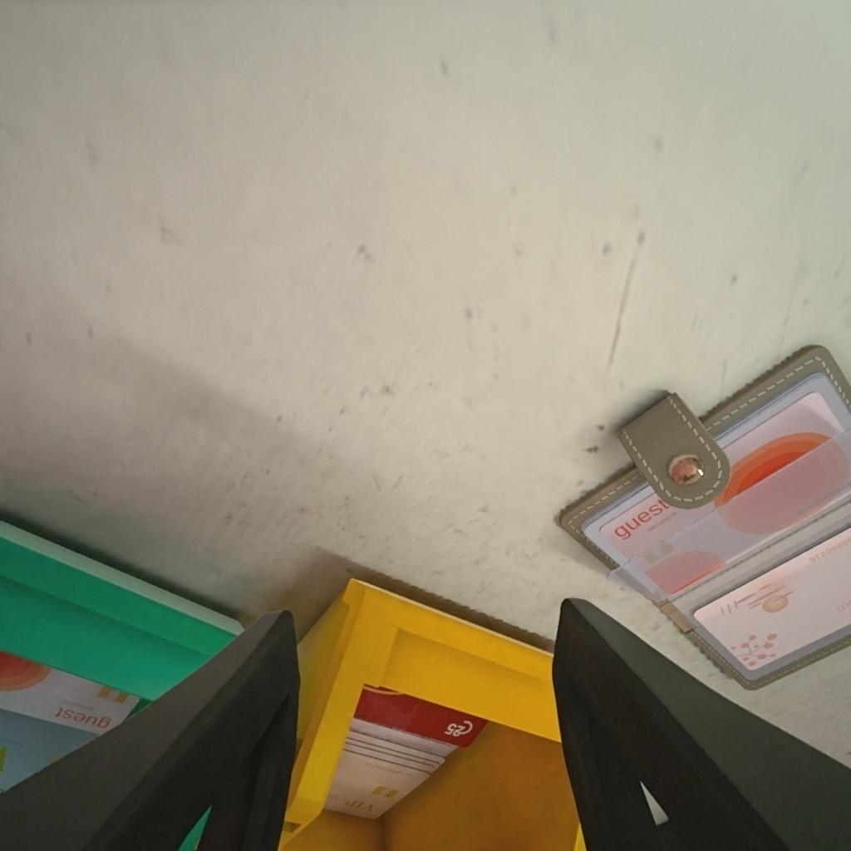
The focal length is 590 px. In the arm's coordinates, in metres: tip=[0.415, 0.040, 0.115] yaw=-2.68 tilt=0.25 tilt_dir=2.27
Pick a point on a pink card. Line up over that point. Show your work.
Pink card: pixel (816, 549)
Going straight down, the gripper lands at: (408, 369)
Offset right in the picture ≈ 0.159 m
Offset up in the picture ≈ -0.084 m
Picture right, in the arm's axes = (cos(yaw), sin(yaw)) = (cos(-2.68), sin(-2.68)) = (-0.895, -0.445)
Picture up, in the arm's axes = (-sin(yaw), cos(yaw)) = (0.445, -0.895)
Move = offset right × picture right + offset up × picture up = 0.159 × (-0.895, -0.445) + (-0.084) × (0.445, -0.895) = (-0.180, 0.004) m
New position = tip + move = (0.415, 0.040) + (-0.180, 0.004) = (0.235, 0.044) m
Length of the move = √((-0.180)² + 0.004²) = 0.180 m
Lined up already (within 0.02 m)? 0.180 ≥ 0.02, so no
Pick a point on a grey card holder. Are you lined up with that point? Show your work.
Grey card holder: pixel (678, 465)
Going straight down, the gripper lands at: (408, 369)
Offset right in the picture ≈ 0.078 m
Offset up in the picture ≈ -0.020 m
Picture right, in the arm's axes = (cos(yaw), sin(yaw)) = (cos(-2.68), sin(-2.68)) = (-0.895, -0.445)
Picture up, in the arm's axes = (-sin(yaw), cos(yaw)) = (0.445, -0.895)
Move = offset right × picture right + offset up × picture up = 0.078 × (-0.895, -0.445) + (-0.020) × (0.445, -0.895) = (-0.079, -0.017) m
New position = tip + move = (0.415, 0.040) + (-0.079, -0.017) = (0.336, 0.023) m
Length of the move = √((-0.079)² + (-0.017)²) = 0.081 m
Lined up (within 0.02 m)? 0.081 ≥ 0.02, so no
